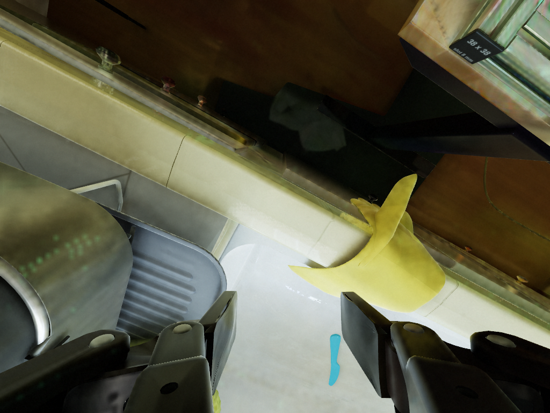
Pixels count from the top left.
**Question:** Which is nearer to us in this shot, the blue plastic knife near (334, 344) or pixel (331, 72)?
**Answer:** The blue plastic knife near (334, 344).

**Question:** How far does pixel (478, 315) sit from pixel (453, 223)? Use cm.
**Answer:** 122.4 cm.

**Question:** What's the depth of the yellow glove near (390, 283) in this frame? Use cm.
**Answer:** 19.7 cm.

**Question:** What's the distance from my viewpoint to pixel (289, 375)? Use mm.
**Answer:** 526 mm.

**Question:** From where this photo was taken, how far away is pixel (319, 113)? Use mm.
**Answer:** 1007 mm.

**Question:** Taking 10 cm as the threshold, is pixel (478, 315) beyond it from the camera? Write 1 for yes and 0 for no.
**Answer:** 1

